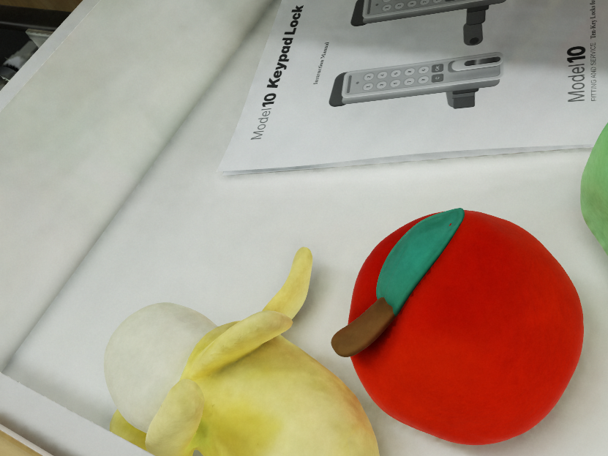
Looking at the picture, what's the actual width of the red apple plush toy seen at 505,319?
roughly 7.9 centimeters
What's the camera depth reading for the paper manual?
roughly 43.4 centimeters
